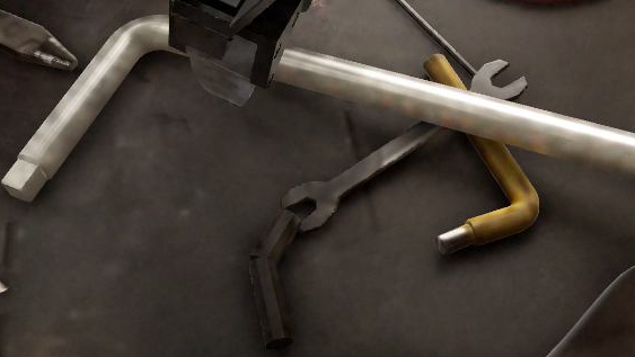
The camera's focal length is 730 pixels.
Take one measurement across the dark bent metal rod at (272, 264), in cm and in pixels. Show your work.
True span: about 5.5 cm
Opposite edges: (267, 348), (276, 212)
Span in pixels = sqrt((276 - 267)^2 + (348 - 212)^2) = 136 px
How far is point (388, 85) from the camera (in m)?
0.306
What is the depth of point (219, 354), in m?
0.271
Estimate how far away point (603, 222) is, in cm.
29.4
